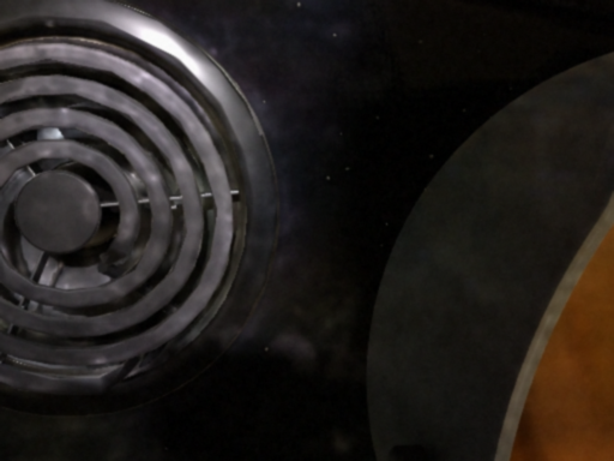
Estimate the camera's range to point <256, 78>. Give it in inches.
12.3 inches

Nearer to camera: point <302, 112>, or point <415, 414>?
point <415, 414>

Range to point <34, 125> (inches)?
11.7 inches

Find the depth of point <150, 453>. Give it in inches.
13.1 inches

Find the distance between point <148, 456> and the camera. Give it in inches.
13.1 inches

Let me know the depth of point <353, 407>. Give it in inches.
13.2 inches

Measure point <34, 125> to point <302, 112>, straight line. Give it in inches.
4.5 inches

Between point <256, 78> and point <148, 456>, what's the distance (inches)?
7.1 inches

